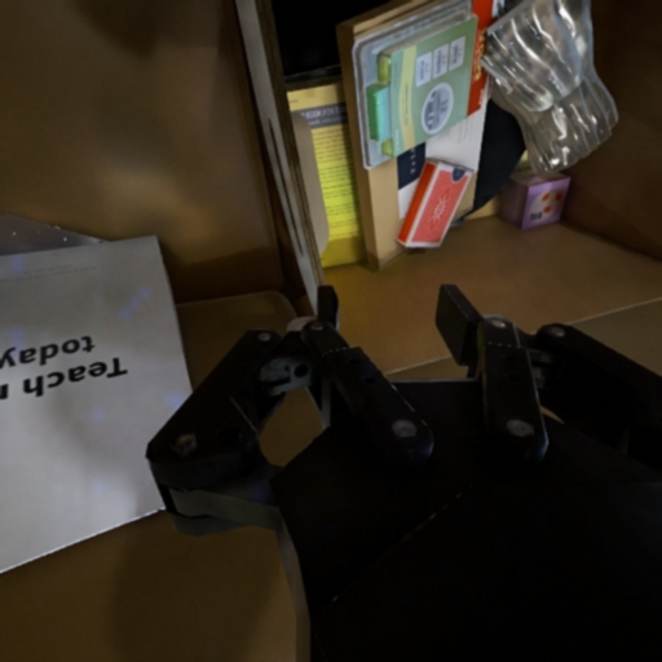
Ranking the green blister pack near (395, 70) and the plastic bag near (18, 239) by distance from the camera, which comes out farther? The plastic bag
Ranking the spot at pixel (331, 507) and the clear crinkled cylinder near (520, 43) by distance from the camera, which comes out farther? The clear crinkled cylinder near (520, 43)
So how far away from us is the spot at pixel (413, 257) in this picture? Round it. About 47 centimetres
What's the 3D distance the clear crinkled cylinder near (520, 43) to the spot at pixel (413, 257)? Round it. About 23 centimetres
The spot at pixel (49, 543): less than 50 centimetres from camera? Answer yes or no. Yes
